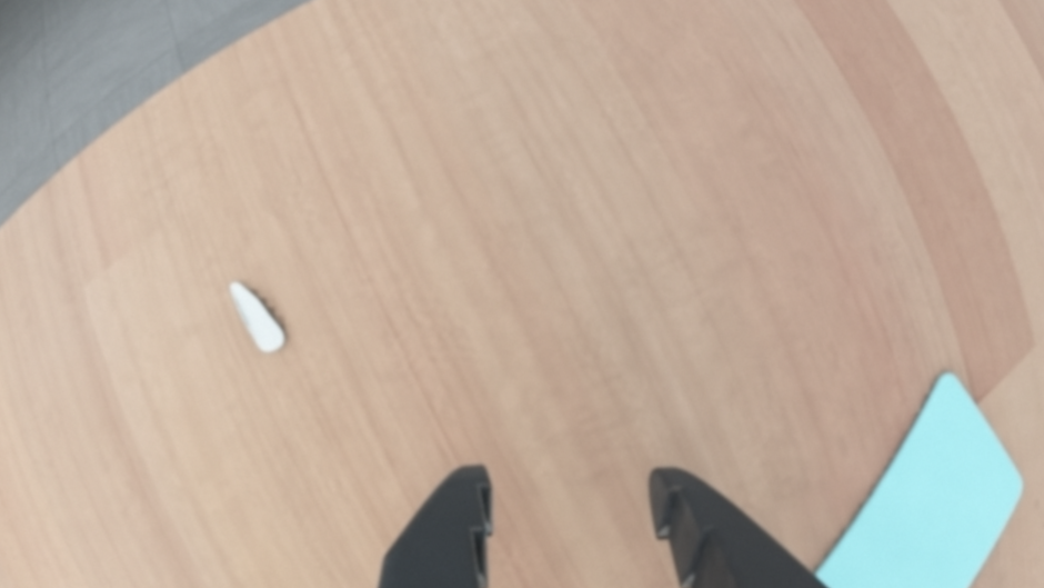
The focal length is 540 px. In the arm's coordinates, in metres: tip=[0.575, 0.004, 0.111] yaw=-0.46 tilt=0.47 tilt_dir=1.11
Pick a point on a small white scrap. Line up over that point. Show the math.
Small white scrap: at (251, 307)
Where the gripper would land: (538, 438)
Gap right in the image ≈ -0.071 m
Gap up in the image ≈ 0.030 m
Image right, in the arm's axes = (cos(yaw), sin(yaw)) = (cos(-0.46), sin(-0.46)) = (0.896, -0.444)
Image up, in the arm's axes = (-sin(yaw), cos(yaw)) = (0.444, 0.896)
Move = gap right × image right + gap up × image up = -0.071 × (0.896, -0.444) + 0.030 × (0.444, 0.896) = (-0.050, 0.058) m
Goal = tip + move = (0.575, 0.004) + (-0.050, 0.058) = (0.525, 0.062) m
Length of the move = √((-0.050)² + 0.058²) = 0.077 m
Lined up already (within 0.02 m)? 0.077 ≥ 0.02, so no
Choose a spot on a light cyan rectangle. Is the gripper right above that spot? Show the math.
Light cyan rectangle: at (947, 482)
Where the gripper would land: (538, 438)
Gap right in the image ≈ 0.130 m
Gap up in the image ≈ -0.021 m
Image right, in the arm's axes = (cos(yaw), sin(yaw)) = (cos(-0.46), sin(-0.46)) = (0.896, -0.444)
Image up, in the arm's axes = (-sin(yaw), cos(yaw)) = (0.444, 0.896)
Move = gap right × image right + gap up × image up = 0.130 × (0.896, -0.444) + (-0.021) × (0.444, 0.896) = (0.107, -0.077) m
Goal = tip + move = (0.575, 0.004) + (0.107, -0.077) = (0.682, -0.073) m
Length of the move = √(0.107² + (-0.077)²) = 0.132 m
Lined up (within 0.02 m)? 0.132 ≥ 0.02, so no
